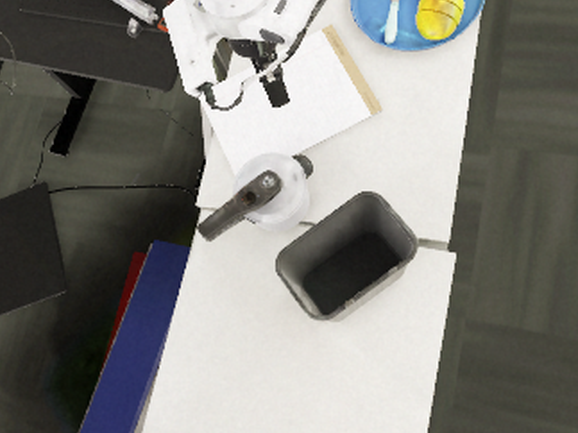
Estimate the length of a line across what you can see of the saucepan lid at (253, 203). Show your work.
Real span ~ 10.0 cm
Edge pixels: (234, 184), (273, 223)
Span in the image = sqrt((273 - 234)**2 + (223 - 184)**2) = 55 px
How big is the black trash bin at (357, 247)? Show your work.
Real span ~ 19.6 cm
Edge pixels: (294, 298), (401, 218)
Span in the image = sqrt((401 - 294)**2 + (298 - 218)**2) = 134 px
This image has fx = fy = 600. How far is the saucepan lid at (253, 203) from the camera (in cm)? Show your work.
Distance from the camera = focal length * real span / span in the image = 600 * 10.0 / 55 = 109.1 cm
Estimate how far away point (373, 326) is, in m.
1.006
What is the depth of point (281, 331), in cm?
104.3
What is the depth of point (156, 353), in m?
1.133
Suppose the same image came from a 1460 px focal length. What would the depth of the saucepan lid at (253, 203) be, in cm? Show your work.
Distance from the camera = focal length * real span / span in the image = 1460 * 10.0 / 55 = 265.5 cm
